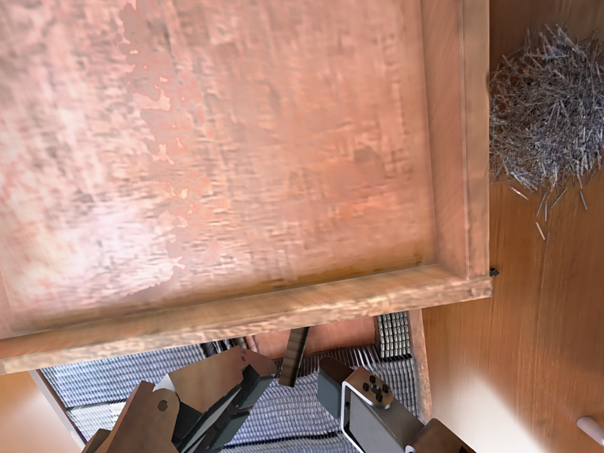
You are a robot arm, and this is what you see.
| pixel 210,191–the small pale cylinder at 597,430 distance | 44.4 cm. |
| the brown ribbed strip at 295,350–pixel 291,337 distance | 1.3 cm. |
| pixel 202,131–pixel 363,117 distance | 8.2 cm. |
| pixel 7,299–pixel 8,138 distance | 10.7 cm. |
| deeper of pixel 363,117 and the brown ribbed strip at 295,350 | The brown ribbed strip at 295,350. |
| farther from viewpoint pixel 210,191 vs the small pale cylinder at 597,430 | The small pale cylinder at 597,430. |
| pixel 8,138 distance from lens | 9.8 cm. |
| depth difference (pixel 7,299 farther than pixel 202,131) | 2.8 cm. |
